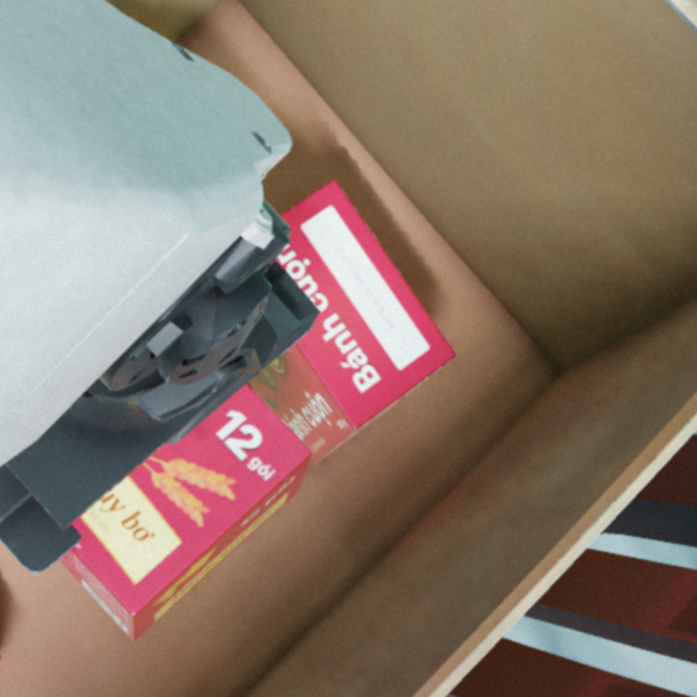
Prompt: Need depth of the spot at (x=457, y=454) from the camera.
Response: 853 millimetres

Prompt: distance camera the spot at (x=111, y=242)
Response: 284 millimetres

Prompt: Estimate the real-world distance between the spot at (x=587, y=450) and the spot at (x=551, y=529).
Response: 69 millimetres

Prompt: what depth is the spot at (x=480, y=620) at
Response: 526 millimetres

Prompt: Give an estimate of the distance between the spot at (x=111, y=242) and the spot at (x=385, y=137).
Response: 566 millimetres

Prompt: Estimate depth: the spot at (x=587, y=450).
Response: 616 millimetres

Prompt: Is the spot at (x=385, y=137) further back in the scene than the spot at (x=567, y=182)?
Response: Yep

